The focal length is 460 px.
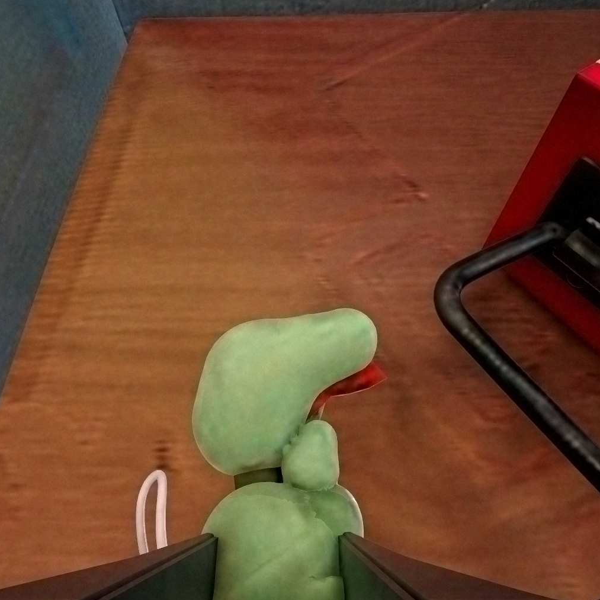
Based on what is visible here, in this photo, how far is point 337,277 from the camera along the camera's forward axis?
0.648 feet

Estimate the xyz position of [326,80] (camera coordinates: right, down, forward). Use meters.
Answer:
(0.015, -0.128, 0.266)

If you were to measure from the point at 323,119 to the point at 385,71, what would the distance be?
5.5cm

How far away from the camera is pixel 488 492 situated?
0.502 feet

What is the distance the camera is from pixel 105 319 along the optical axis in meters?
0.19

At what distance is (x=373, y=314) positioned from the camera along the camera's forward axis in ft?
0.62

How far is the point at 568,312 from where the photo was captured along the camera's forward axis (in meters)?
0.18

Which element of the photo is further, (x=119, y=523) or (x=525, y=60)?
(x=525, y=60)

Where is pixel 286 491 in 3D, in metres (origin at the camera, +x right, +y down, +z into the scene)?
(-0.003, 0.039, 0.093)

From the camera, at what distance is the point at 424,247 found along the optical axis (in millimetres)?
204

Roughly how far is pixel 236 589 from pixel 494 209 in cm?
19.3

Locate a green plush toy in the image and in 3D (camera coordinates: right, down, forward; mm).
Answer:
(325, 355), at (6, 13, 103)

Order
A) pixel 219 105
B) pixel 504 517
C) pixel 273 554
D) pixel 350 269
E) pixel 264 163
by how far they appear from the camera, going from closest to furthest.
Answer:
pixel 273 554
pixel 504 517
pixel 350 269
pixel 264 163
pixel 219 105

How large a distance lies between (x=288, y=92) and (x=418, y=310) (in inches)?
6.05

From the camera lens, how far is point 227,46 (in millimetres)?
286

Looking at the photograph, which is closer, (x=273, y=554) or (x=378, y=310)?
(x=273, y=554)

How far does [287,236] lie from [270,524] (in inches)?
5.65

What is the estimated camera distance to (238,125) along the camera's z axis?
0.814 ft
